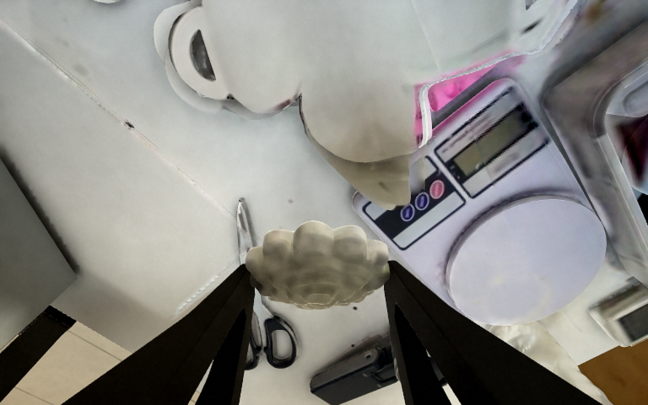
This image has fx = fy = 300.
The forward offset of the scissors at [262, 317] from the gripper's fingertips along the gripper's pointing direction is 0.124 m.
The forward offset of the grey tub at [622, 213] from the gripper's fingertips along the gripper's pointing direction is 0.110 m.
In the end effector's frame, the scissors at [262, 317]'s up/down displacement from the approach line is 0.183 m down.
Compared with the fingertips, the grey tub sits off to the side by 0.240 m right.
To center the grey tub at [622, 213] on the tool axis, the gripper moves 0.240 m right and 0.052 m down.
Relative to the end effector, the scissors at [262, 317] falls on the left.
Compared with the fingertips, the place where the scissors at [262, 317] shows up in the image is lower.
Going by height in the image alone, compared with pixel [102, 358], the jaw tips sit higher.
